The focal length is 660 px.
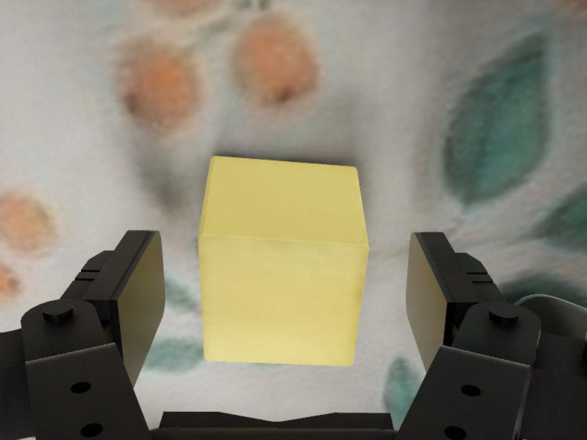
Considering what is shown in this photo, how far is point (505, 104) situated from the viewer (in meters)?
0.155

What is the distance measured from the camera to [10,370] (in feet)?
0.344

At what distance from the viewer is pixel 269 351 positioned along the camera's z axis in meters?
0.150

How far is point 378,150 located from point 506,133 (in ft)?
0.101

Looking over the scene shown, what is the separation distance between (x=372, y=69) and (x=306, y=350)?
0.066 m

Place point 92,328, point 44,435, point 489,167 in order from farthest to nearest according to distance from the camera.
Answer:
point 489,167
point 92,328
point 44,435

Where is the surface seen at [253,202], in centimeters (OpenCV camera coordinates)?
(-0.9, -0.4, 14.4)

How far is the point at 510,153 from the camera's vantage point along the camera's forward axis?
0.162 m

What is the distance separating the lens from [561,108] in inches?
6.10

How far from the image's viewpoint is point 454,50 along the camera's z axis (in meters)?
0.147

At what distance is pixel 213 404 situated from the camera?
212 mm

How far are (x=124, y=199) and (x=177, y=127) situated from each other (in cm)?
2.6

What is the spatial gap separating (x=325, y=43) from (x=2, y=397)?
9.6 centimetres

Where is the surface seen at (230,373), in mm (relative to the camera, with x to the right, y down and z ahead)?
(-20, 48, 204)

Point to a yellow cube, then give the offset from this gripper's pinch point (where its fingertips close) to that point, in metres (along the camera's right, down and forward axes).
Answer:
[293,275], offset (0.002, -0.001, -0.016)

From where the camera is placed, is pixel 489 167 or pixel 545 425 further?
pixel 489 167

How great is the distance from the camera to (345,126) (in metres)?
0.158

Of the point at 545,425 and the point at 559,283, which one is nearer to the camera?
the point at 545,425
